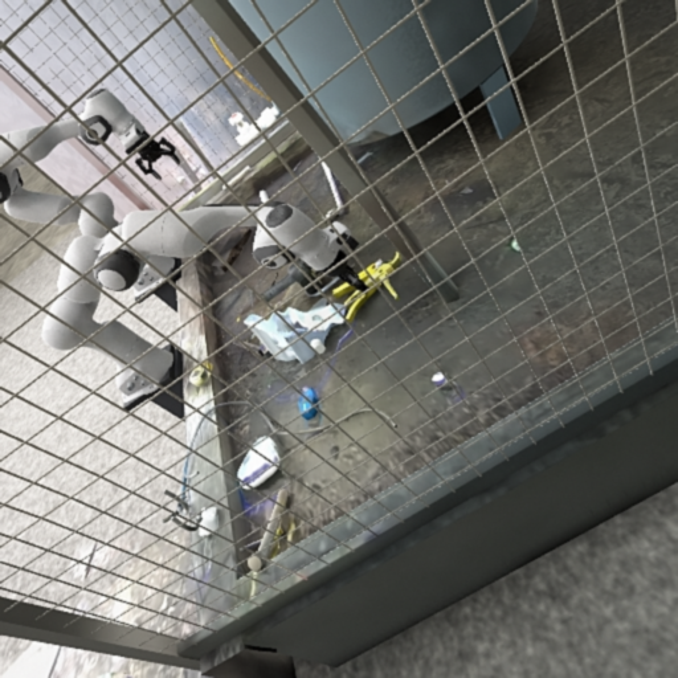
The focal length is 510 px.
(1) Estimate depth: point <197, 427>.
A) 5.37 m
B) 0.76 m
C) 2.80 m
D) 1.46 m
Solution: D
(2) More than 0.7 m between the camera and point <97, 101>?
A) No
B) Yes
Solution: B
(3) Checking: how far is point <327, 257> from point <333, 23>?
A) 0.19 m
B) 0.29 m
C) 0.43 m
D) 0.63 m
Solution: D
(4) How far does point <380, 119> lie from the point of view of this shot?
A) 1.52 m
B) 0.90 m
Solution: A
(5) I'd like to know the distance between point <343, 256> and point <313, 65>.
A) 1.19 m
B) 0.60 m
Solution: B
